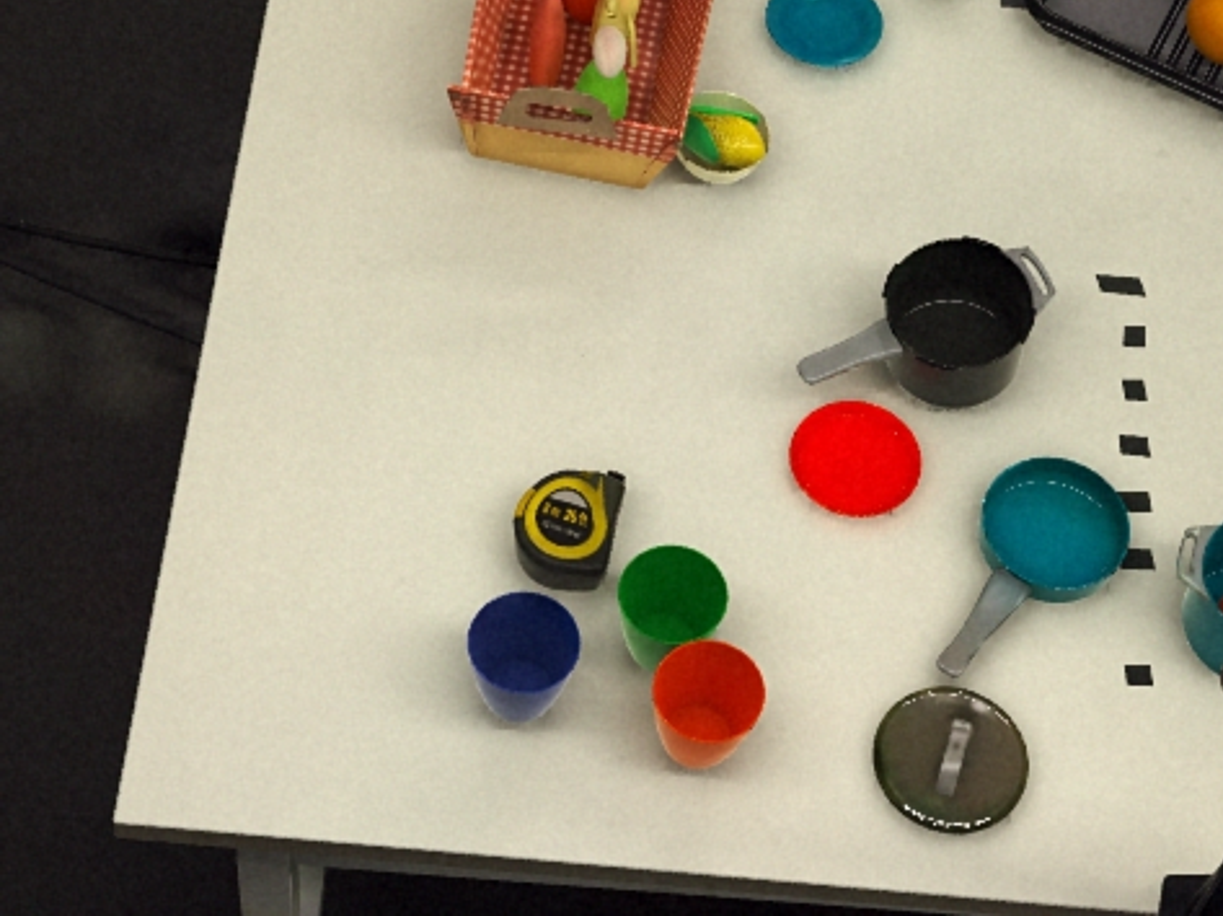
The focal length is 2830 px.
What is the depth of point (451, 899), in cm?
271.3
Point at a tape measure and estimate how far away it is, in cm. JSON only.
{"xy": [552, 552], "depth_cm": 202.2}
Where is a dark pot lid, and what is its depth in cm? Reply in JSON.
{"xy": [937, 754], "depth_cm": 201.5}
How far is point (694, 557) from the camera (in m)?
2.004
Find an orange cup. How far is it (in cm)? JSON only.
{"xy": [704, 684], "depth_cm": 200.2}
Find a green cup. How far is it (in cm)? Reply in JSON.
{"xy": [681, 586], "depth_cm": 203.2}
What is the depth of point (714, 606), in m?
2.012
